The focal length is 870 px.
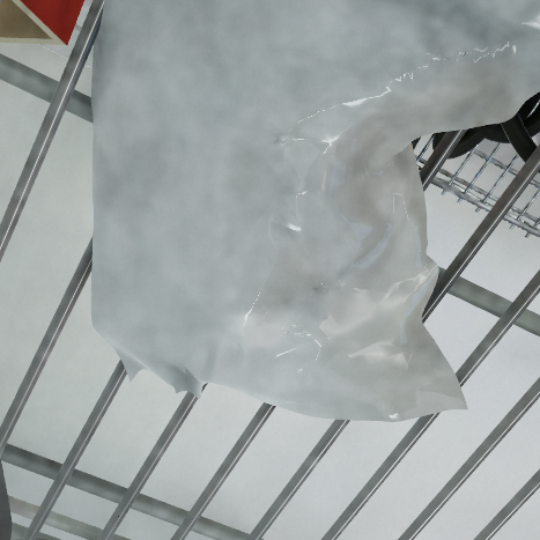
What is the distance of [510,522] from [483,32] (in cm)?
118.0

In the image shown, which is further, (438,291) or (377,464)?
(377,464)

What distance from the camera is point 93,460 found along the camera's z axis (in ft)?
3.765

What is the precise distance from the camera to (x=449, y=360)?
3.537 feet

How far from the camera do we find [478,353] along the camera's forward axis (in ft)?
0.733

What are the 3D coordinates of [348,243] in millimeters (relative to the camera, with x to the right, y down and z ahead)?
(16, -5, 173)

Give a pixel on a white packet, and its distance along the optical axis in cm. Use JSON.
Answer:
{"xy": [258, 282], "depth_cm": 17.1}

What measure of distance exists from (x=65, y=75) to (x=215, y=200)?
0.155 feet

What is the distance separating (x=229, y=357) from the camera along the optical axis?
18.2 centimetres

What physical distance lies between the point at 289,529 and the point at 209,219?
1.116 m

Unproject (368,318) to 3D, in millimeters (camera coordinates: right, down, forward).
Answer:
(21, 10, 184)

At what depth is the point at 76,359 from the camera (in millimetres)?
1065

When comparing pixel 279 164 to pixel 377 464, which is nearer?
pixel 279 164

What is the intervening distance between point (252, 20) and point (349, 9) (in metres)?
0.018

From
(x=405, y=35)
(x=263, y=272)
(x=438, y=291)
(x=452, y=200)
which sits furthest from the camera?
(x=452, y=200)

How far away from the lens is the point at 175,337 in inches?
7.26

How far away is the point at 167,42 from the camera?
0.544 feet

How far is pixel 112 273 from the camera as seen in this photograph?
0.194 metres
